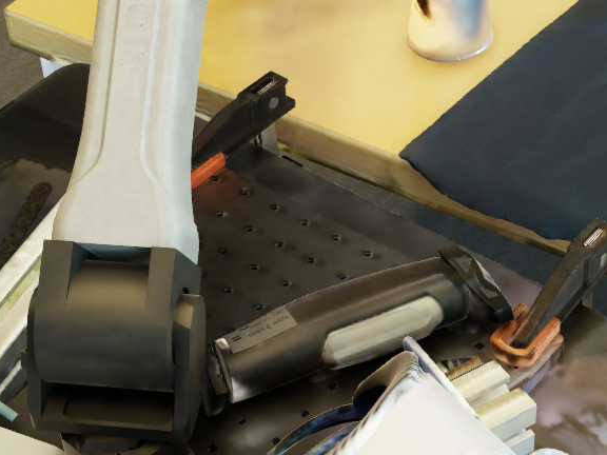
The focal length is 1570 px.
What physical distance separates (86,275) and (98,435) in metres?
0.08

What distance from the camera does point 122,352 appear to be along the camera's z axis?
2.455 ft

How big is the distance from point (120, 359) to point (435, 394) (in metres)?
0.15

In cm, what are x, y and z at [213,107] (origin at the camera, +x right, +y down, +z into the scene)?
(-6.6, -8.8, 115.7)

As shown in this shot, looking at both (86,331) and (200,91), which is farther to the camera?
(200,91)

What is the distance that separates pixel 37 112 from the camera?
3.740 ft

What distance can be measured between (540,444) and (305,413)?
13.4 cm

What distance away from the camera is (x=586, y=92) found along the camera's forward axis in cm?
110.6

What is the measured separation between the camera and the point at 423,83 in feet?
3.71

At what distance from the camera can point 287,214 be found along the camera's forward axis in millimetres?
1021

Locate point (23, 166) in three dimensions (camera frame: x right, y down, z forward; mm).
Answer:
(-195, -42, 1094)

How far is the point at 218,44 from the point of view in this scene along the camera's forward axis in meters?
1.18

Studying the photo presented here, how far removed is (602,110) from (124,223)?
45.0 centimetres

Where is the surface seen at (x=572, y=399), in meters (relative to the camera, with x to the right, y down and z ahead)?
(0.155, 0.099, 0.907)

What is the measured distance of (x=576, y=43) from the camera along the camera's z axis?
114.9cm

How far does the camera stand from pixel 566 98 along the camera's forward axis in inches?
43.40

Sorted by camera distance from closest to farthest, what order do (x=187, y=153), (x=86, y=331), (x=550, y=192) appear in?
(x=86, y=331), (x=187, y=153), (x=550, y=192)

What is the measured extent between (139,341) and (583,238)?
31.5 cm

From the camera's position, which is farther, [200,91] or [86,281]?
[200,91]

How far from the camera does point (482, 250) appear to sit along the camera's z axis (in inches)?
81.30

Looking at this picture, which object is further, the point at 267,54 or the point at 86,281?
the point at 267,54

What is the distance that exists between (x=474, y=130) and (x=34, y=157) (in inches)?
12.12

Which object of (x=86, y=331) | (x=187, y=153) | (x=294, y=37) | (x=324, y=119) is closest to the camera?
(x=86, y=331)
